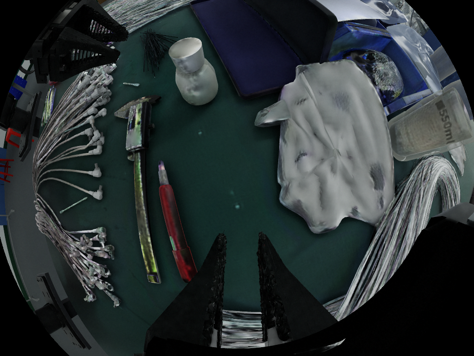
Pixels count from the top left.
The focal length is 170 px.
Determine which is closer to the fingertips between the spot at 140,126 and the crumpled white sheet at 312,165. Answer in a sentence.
Measured against the spot at 140,126 and the crumpled white sheet at 312,165, the gripper tips sit closer to the crumpled white sheet at 312,165.

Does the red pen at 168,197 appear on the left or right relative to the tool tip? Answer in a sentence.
To grasp the red pen at 168,197, the jaws have to slide left.

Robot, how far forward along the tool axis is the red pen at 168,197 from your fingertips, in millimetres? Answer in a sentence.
Along where the gripper points, the separation between its tips and the red pen at 168,197 is 55mm.

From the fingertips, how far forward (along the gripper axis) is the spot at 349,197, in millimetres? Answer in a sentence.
Along the tool axis, the spot at 349,197 sits beyond the tool tip by 46mm.

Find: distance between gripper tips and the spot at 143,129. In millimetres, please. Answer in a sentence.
The separation between the fingertips and the spot at 143,129 measures 159mm.

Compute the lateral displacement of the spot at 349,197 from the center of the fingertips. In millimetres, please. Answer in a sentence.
The left/right displacement of the spot at 349,197 relative to the tool tip is 116mm to the right.

